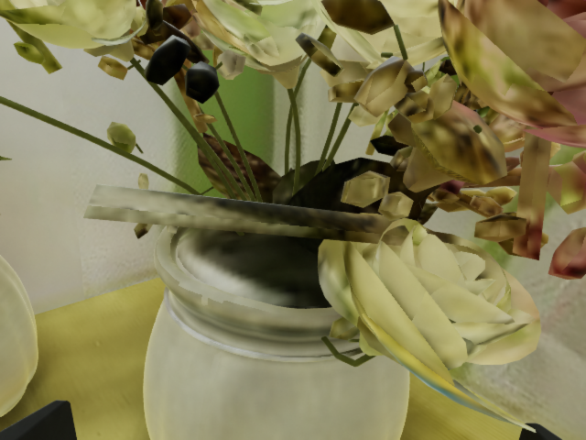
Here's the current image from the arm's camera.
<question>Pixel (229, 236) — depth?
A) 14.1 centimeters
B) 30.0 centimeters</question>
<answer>A</answer>
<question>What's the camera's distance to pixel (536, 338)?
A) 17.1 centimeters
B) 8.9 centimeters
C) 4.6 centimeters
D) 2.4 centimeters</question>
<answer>B</answer>
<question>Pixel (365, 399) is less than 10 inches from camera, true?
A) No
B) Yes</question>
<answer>B</answer>
